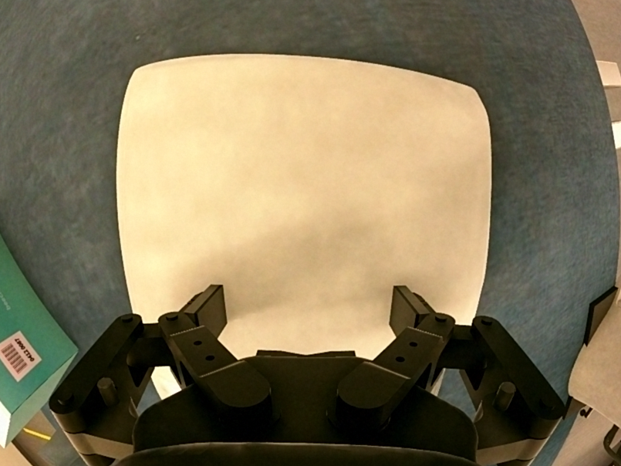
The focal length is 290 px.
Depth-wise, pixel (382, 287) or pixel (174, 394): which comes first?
Pixel (174, 394).
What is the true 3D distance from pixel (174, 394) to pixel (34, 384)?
7.5 inches.
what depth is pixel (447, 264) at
5.3 inches.
